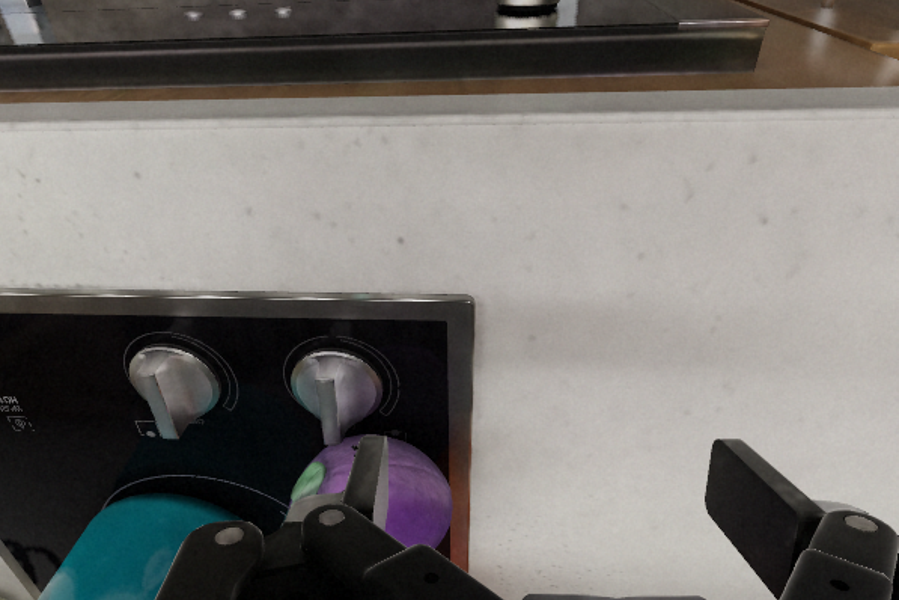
the stove knob at column 336, row 400 forward separation from the gripper tips along the approach axis	6.9 cm
tool tip to the spot at pixel column 833, row 137 along axis	4.8 cm
the spot at pixel column 708, row 55 up/down offset (gripper frame)	13.5 cm up
